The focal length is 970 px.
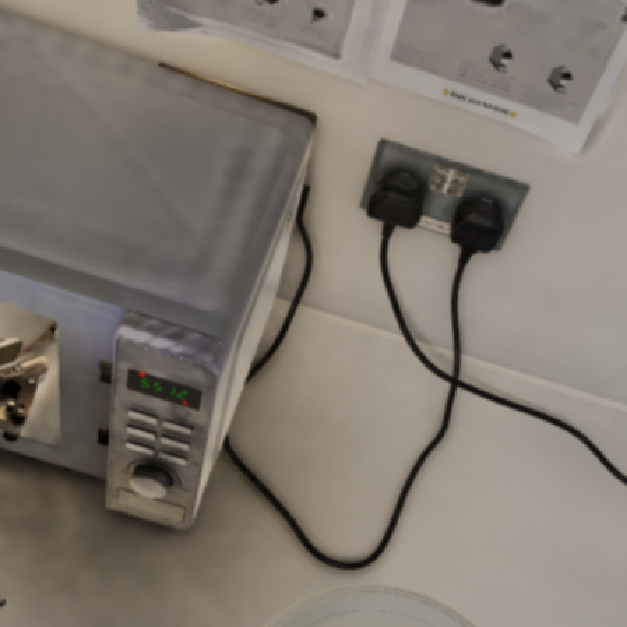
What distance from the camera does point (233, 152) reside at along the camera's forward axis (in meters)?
0.838

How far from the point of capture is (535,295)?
0.996m

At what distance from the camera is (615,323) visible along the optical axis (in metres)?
0.998

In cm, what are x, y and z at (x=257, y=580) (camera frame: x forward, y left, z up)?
(85.7, 5.0, -24.0)

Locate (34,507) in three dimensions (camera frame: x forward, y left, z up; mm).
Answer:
(864, 246, -173)

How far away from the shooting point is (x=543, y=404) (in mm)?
1063

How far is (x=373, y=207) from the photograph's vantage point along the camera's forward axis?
930 mm

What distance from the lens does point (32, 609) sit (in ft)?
2.631

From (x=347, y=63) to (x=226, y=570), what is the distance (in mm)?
452

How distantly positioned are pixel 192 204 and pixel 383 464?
33.8 centimetres

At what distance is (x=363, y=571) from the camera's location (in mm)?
882

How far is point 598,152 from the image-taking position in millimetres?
864

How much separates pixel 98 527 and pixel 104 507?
0.021 metres

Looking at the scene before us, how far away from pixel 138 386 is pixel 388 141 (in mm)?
338
